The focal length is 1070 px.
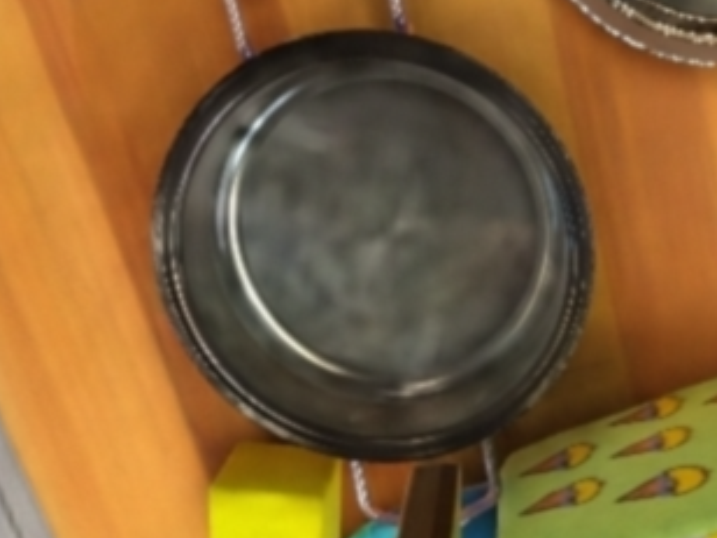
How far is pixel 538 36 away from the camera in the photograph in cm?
25.4

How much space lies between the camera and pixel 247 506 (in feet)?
0.885

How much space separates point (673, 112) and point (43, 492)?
7.94 inches

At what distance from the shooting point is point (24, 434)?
0.308 metres

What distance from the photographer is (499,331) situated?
27.4cm

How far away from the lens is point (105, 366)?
0.298 metres

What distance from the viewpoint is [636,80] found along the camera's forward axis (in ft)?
0.830

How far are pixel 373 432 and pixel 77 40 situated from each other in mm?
117

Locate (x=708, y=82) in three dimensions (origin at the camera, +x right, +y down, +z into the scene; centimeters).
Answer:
(8.2, -4.3, 25.0)

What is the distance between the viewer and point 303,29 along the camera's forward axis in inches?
10.37

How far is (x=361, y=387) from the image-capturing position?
0.283 m

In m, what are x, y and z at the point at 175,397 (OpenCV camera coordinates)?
(-0.049, 0.035, 0.297)

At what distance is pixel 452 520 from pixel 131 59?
173 millimetres

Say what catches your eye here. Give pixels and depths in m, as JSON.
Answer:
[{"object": "metal pan", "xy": [315, 168], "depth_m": 0.270}]
